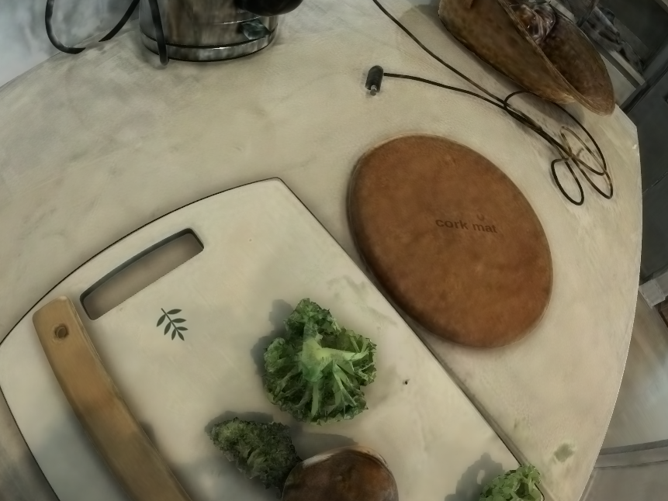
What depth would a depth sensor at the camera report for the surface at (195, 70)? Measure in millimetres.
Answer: 280
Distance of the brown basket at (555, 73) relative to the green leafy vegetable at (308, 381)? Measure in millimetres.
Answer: 451
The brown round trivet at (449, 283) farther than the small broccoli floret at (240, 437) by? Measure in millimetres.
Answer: 92
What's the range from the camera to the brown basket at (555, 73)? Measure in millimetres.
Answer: 354
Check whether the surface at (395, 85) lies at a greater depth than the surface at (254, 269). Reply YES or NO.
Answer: YES
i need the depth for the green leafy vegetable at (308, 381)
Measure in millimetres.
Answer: 150
